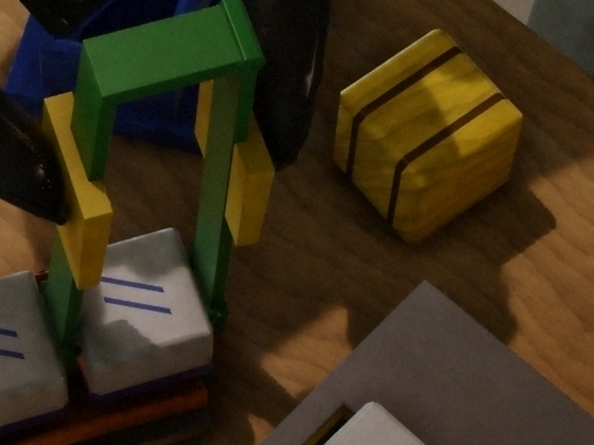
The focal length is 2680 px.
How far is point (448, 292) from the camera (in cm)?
57.0
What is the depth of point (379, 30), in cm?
60.1
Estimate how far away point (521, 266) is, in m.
0.57
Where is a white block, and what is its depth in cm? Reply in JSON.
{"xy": [17, 362], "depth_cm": 53.0}
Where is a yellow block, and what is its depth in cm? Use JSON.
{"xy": [434, 99], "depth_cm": 56.0}
